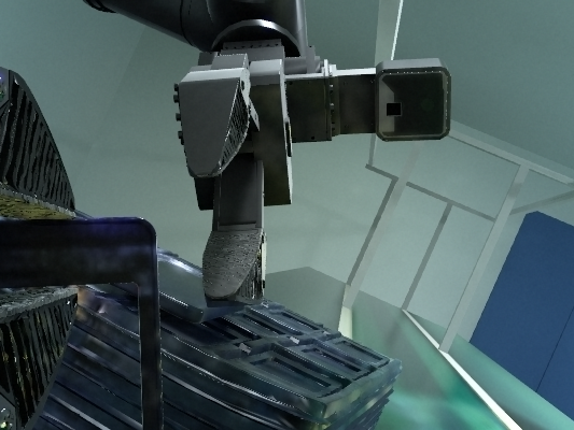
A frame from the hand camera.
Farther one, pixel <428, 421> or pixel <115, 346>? pixel <428, 421>
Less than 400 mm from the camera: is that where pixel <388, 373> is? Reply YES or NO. NO
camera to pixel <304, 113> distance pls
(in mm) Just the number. 475
